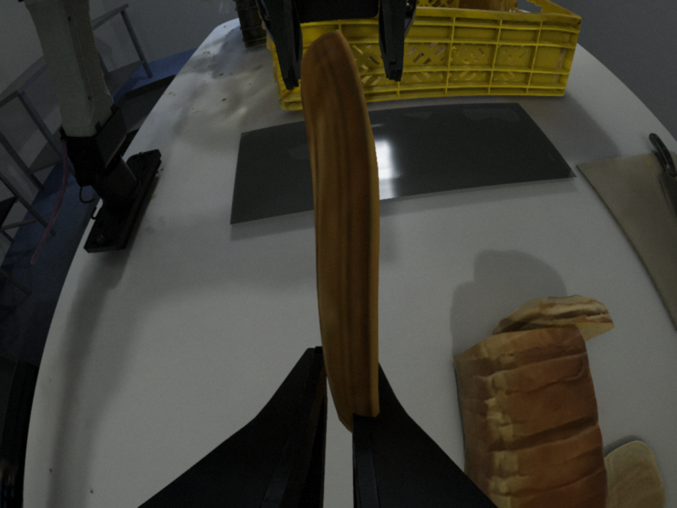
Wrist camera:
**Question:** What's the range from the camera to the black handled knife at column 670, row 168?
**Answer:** About 390 millimetres

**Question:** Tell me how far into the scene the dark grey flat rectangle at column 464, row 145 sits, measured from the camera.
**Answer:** About 450 millimetres

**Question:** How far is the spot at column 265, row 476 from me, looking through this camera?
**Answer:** About 41 millimetres

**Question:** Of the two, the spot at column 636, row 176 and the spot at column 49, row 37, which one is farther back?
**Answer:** The spot at column 636, row 176

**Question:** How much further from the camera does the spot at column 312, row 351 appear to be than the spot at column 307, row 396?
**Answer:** About 25 millimetres

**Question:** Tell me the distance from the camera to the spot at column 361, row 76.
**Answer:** About 513 millimetres

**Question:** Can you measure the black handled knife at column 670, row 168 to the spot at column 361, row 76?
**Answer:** About 607 millimetres

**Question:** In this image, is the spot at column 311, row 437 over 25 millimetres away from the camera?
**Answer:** Yes

